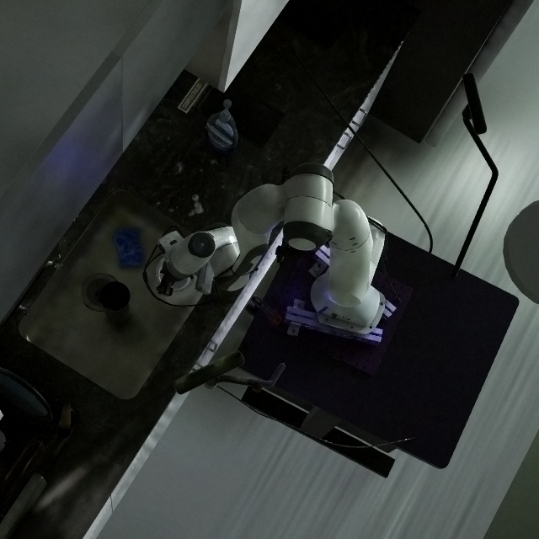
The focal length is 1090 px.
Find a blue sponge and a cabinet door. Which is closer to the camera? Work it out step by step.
Blue sponge: at (122, 239), depth ≈ 326.8 cm
Cabinet door: at (237, 50), depth ≈ 265.1 cm
Comparison: 265.1 < 326.8
Closer: cabinet door
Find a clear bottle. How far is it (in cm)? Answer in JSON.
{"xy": [227, 136], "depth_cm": 310.8}
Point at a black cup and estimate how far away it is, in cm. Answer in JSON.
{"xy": [115, 294], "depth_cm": 310.3}
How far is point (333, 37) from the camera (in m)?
3.681
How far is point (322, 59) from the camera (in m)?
3.395
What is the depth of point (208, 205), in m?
3.203
